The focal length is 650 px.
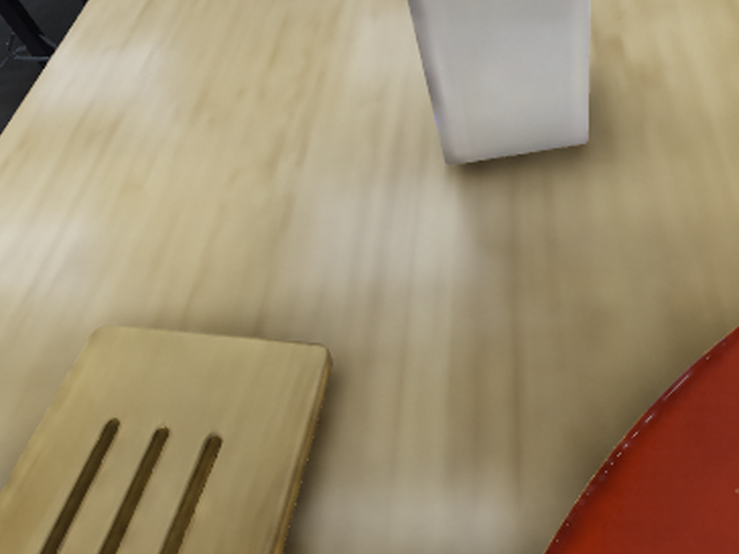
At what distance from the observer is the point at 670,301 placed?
0.418 feet

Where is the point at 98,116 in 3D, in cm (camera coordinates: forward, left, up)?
(21.2, 8.7, 5.2)

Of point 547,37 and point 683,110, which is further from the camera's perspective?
point 683,110

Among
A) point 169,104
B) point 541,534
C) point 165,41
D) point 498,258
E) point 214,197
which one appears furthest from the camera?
point 165,41

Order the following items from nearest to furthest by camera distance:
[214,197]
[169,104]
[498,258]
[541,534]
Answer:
[541,534] < [498,258] < [214,197] < [169,104]

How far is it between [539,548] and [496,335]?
0.040 metres

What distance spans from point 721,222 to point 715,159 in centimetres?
1.8

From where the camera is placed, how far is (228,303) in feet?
0.509

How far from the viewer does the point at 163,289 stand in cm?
16.3

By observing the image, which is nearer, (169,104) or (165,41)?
(169,104)

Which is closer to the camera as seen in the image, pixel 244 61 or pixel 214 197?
pixel 214 197

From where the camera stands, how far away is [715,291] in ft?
0.414

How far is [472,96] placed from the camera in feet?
0.470

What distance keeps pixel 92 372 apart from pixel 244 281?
38 millimetres

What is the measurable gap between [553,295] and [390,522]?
5.5cm

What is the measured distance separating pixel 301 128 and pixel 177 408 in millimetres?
86

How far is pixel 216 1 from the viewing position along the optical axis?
0.237 metres

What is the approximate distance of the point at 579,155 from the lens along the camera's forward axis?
0.154 meters

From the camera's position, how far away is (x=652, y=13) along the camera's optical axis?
177mm

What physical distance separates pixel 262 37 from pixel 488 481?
0.534 ft

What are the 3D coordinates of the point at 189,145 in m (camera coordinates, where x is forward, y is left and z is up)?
(0.192, 0.052, 0.039)

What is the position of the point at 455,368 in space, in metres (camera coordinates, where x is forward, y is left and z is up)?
(0.131, -0.017, -0.018)

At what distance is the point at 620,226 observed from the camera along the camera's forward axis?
0.460 feet
